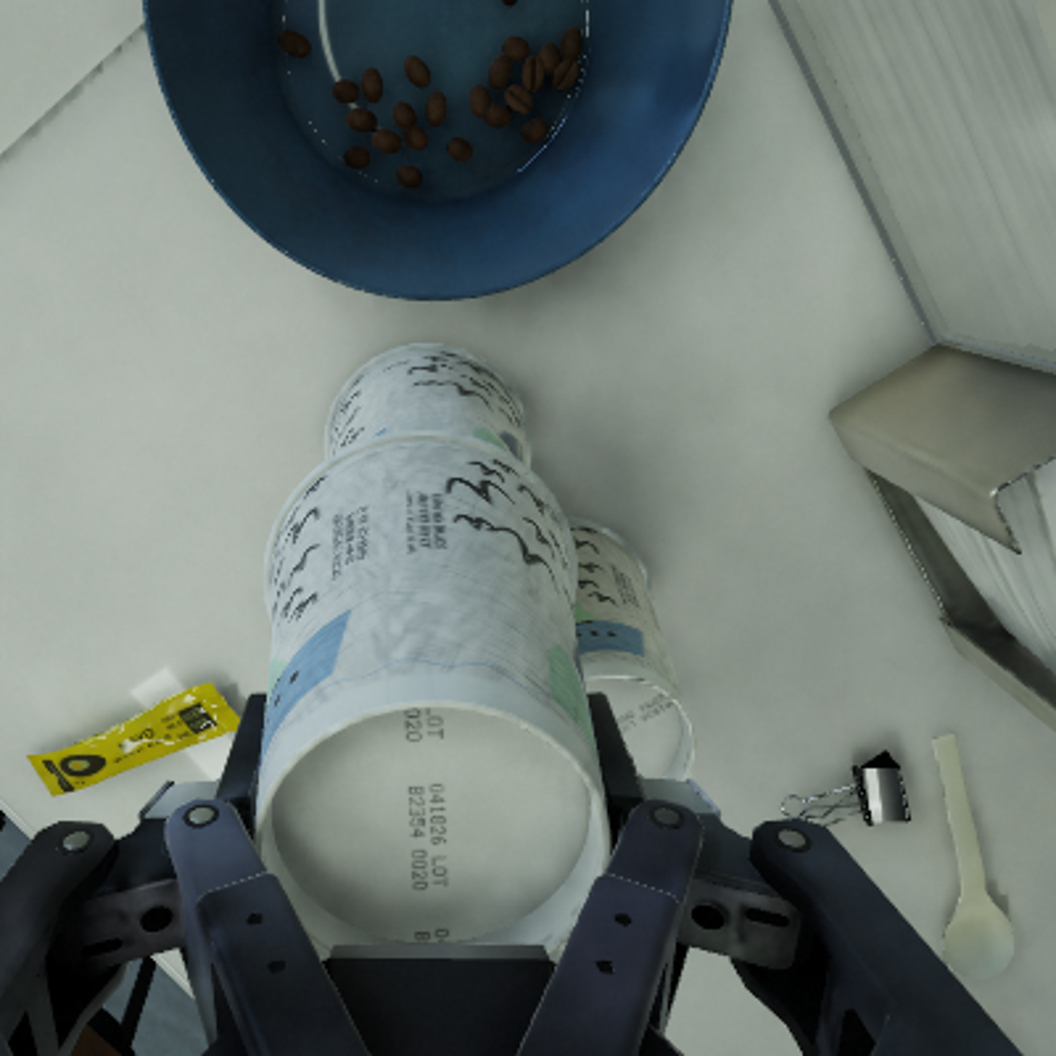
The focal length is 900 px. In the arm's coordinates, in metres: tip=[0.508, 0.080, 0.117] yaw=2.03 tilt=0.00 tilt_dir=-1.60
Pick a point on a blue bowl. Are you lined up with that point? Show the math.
Blue bowl: pixel (278, 104)
Where the gripper would land: (419, 559)
Gap right in the image ≈ -0.052 m
Gap up in the image ≈ 0.141 m
Image right, in the arm's axes = (cos(yaw), sin(yaw)) = (cos(2.03), sin(2.03)) = (-0.443, 0.896)
Image up, in the arm's axes = (-sin(yaw), cos(yaw)) = (-0.896, -0.443)
Move = gap right × image right + gap up × image up = -0.052 × (-0.443, 0.896) + 0.141 × (-0.896, -0.443) = (-0.103, -0.109) m
New position = tip + move = (0.508, 0.080) + (-0.103, -0.109) = (0.405, -0.029) m
Distance to move = √((-0.103)² + (-0.109)²) = 0.150 m
Lined up (within 0.02 m)? 0.150 ≥ 0.02, so no
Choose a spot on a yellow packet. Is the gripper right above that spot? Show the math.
Yellow packet: pixel (172, 727)
Where the gripper would land: (419, 559)
Gap right in the image ≈ -0.113 m
Gap up in the image ≈ -0.125 m
Image right, in the arm's axes = (cos(yaw), sin(yaw)) = (cos(2.03), sin(2.03)) = (-0.443, 0.896)
Image up, in the arm's axes = (-sin(yaw), cos(yaw)) = (-0.896, -0.443)
Move = gap right × image right + gap up × image up = -0.113 × (-0.443, 0.896) + (-0.125) × (-0.896, -0.443) = (0.162, -0.046) m
New position = tip + move = (0.508, 0.080) + (0.162, -0.046) = (0.670, 0.034) m
Distance to move = √(0.162² + (-0.046)²) = 0.168 m
Lined up (within 0.02 m)? 0.168 ≥ 0.02, so no
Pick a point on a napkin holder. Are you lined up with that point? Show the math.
Napkin holder: pixel (1001, 410)
Where the gripper would land: (419, 559)
Gap right in the image ≈ 0.195 m
Gap up in the image ≈ 0.042 m
Image right, in the arm's axes = (cos(yaw), sin(yaw)) = (cos(2.03), sin(2.03)) = (-0.443, 0.896)
Image up, in the arm's axes = (-sin(yaw), cos(yaw)) = (-0.896, -0.443)
Move = gap right × image right + gap up × image up = 0.195 × (-0.443, 0.896) + 0.042 × (-0.896, -0.443) = (-0.124, 0.156) m
New position = tip + move = (0.508, 0.080) + (-0.124, 0.156) = (0.384, 0.236) m
Distance to move = √((-0.124)² + 0.156²) = 0.199 m
Lined up (within 0.02 m)? 0.199 ≥ 0.02, so no
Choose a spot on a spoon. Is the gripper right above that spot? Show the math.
Spoon: pixel (980, 920)
Where the gripper would land: (419, 559)
Gap right in the image ≈ 0.294 m
Gap up in the image ≈ -0.241 m
Image right, in the arm's axes = (cos(yaw), sin(yaw)) = (cos(2.03), sin(2.03)) = (-0.443, 0.896)
Image up, in the arm's axes = (-sin(yaw), cos(yaw)) = (-0.896, -0.443)
Move = gap right × image right + gap up × image up = 0.294 × (-0.443, 0.896) + (-0.241) × (-0.896, -0.443) = (0.086, 0.370) m
New position = tip + move = (0.508, 0.080) + (0.086, 0.370) = (0.594, 0.450) m
Distance to move = √(0.086² + 0.370²) = 0.380 m
Lined up (within 0.02 m)? 0.380 ≥ 0.02, so no
